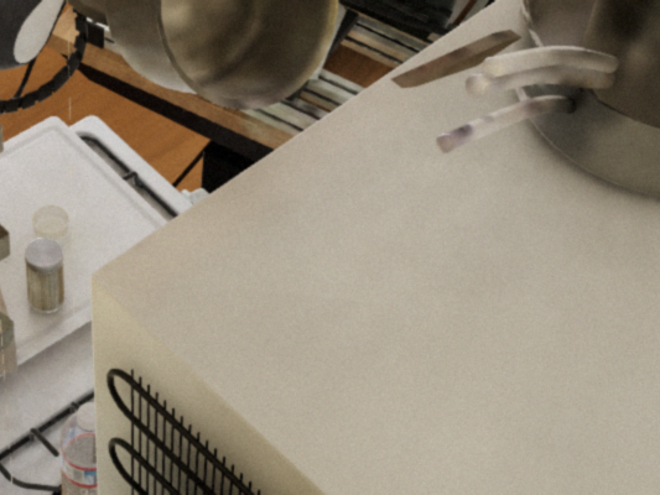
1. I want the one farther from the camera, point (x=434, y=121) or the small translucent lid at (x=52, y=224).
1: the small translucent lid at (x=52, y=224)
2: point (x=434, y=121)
1: the small translucent lid at (x=52, y=224)
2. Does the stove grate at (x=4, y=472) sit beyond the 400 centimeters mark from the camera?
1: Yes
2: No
2: No
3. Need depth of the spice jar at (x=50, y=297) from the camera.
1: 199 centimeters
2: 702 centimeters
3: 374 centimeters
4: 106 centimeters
1: 199 centimeters
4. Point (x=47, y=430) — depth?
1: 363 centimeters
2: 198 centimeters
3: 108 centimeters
2: 198 centimeters
